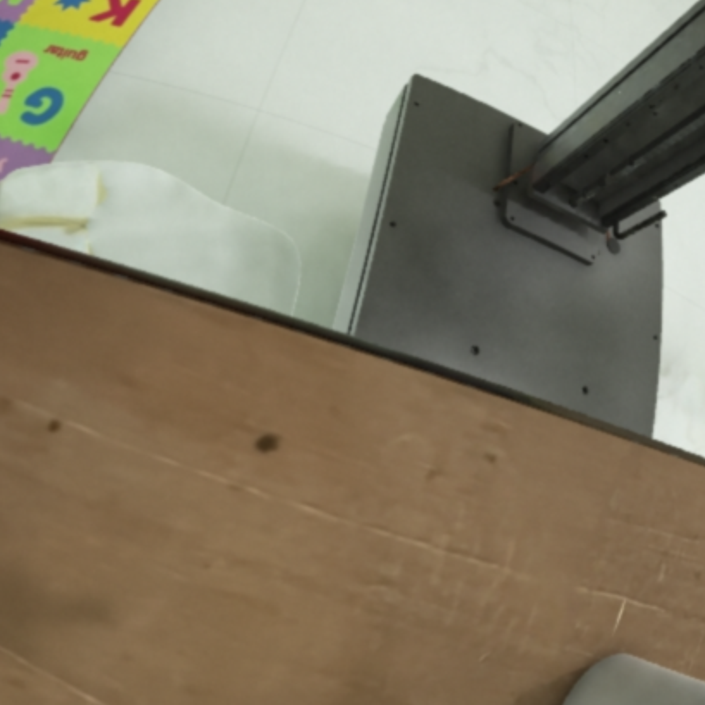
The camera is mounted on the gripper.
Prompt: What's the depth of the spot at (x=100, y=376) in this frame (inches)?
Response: 9.2 inches

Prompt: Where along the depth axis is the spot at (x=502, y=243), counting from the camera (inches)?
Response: 27.8 inches

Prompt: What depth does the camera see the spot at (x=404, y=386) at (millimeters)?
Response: 276 millimeters

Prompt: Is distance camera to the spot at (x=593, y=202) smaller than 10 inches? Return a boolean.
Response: False

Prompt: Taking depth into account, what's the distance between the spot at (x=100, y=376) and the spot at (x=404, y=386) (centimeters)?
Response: 15.2 centimeters

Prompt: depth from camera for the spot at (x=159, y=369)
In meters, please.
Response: 0.241 meters

